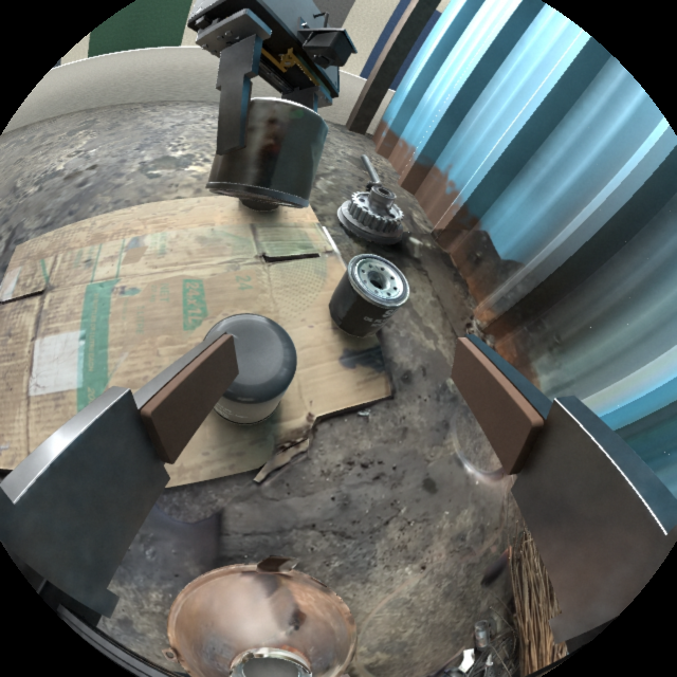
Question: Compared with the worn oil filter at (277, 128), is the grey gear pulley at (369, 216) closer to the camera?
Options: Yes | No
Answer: No

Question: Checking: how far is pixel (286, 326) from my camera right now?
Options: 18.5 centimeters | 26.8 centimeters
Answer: 26.8 centimeters

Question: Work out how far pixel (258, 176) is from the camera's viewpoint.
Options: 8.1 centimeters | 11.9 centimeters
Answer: 11.9 centimeters

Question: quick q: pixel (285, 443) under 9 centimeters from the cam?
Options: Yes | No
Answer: No

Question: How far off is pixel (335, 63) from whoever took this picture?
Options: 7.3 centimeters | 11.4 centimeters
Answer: 11.4 centimeters

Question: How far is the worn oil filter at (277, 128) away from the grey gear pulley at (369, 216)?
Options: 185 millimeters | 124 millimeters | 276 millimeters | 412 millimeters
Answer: 276 millimeters

